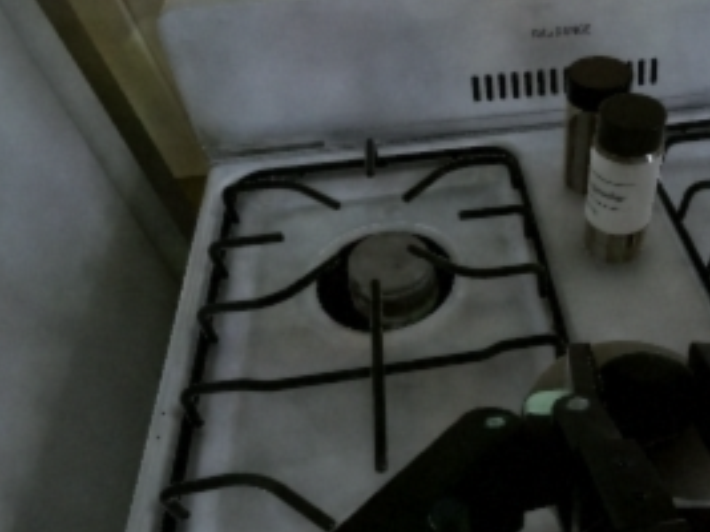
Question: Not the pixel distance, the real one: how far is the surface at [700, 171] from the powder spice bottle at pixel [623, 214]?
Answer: 18.3cm

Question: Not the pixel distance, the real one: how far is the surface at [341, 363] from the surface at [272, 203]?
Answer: 18.0cm

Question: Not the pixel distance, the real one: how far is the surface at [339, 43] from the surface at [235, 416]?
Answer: 29.0cm

